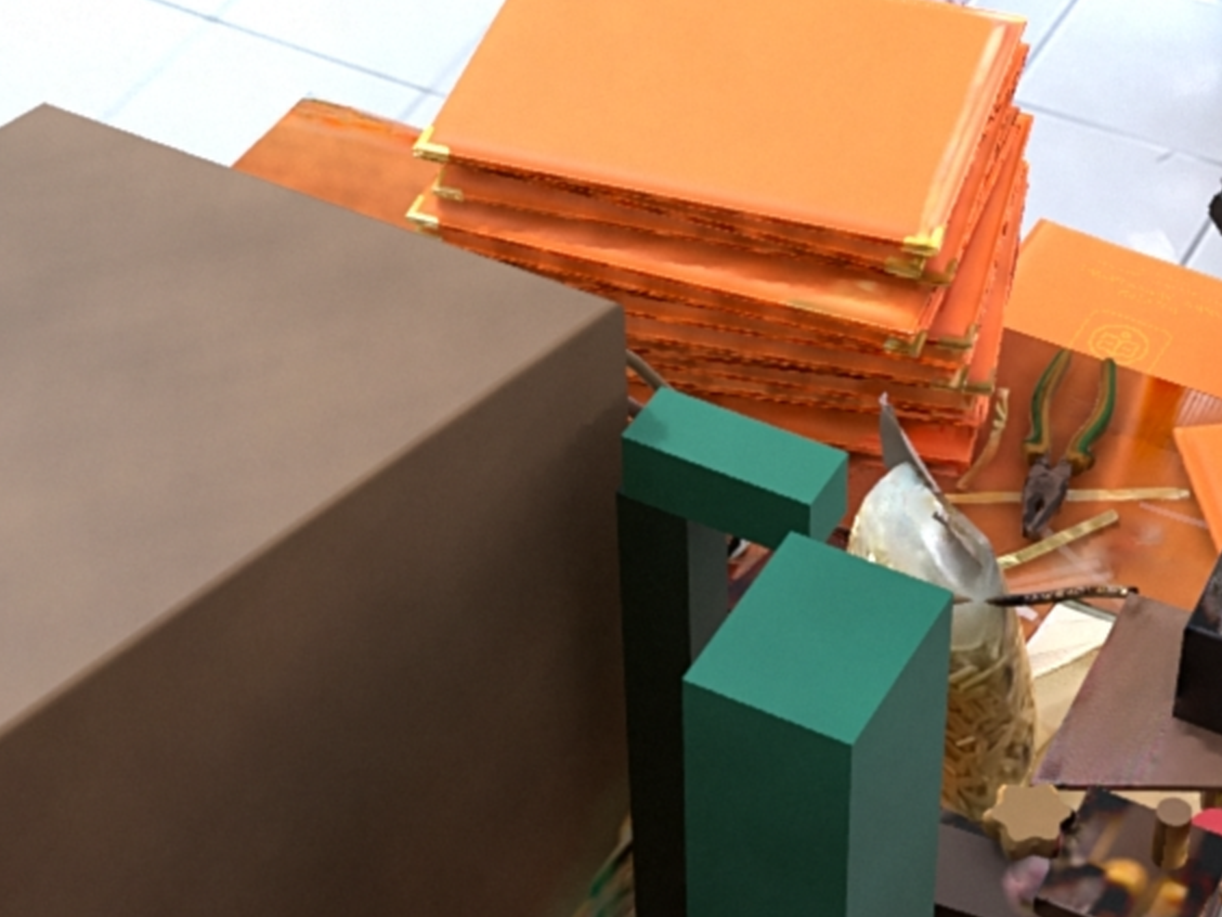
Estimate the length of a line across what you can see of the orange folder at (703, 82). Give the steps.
Physical span ~ 34.1 cm
Edges: (481, 39), (981, 137)
Apparent span = sqrt((981 - 481)**2 + (137 - 39)**2) = 510 px
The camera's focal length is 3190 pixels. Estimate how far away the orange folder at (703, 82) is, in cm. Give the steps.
Depth = focal length * physical span / apparent span = 3190 * 34.1 / 510 = 213.3 cm
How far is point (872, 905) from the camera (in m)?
1.433
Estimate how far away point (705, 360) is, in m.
2.087
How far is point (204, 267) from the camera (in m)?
1.457
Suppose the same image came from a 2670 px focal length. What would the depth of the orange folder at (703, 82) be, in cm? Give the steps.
Depth = focal length * physical span / apparent span = 2670 * 34.1 / 510 = 178.5 cm
